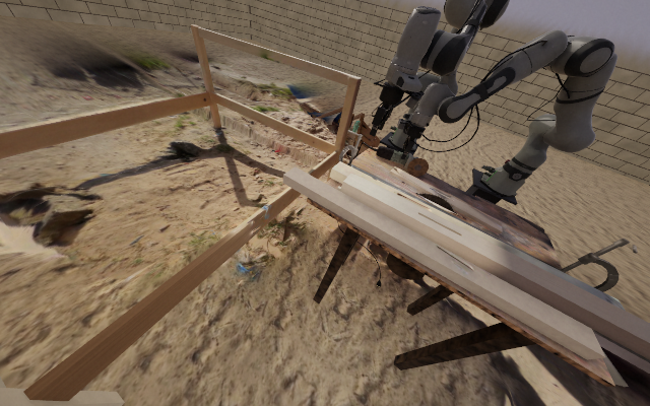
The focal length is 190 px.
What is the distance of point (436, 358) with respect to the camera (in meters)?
0.864

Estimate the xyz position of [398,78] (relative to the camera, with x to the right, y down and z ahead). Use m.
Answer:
(0.224, -0.378, 0.573)

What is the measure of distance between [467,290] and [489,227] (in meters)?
0.400

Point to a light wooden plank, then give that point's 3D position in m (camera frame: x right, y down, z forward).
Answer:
(508, 265), at (0.551, 0.188, 0.568)

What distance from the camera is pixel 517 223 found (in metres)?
0.892

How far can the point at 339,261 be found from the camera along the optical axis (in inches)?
34.02

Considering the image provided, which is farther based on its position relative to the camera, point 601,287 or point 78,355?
point 601,287

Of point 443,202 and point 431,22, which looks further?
point 443,202

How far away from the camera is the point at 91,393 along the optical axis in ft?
2.250

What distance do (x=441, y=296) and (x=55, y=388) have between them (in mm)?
1561

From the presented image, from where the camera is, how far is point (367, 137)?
2615 millimetres

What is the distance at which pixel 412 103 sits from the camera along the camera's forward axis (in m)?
0.585

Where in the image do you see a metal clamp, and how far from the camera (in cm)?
(610,272), 62.9 cm

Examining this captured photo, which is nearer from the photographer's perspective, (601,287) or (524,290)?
(524,290)

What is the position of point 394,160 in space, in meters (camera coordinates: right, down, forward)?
(0.384, -0.233, 1.041)

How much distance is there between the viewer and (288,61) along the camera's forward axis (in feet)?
5.383

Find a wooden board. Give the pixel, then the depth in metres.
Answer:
[637,357], 0.502 metres

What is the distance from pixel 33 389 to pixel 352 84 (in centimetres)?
199.7

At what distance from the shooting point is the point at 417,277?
760 millimetres

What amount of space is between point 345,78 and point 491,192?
50.66 inches
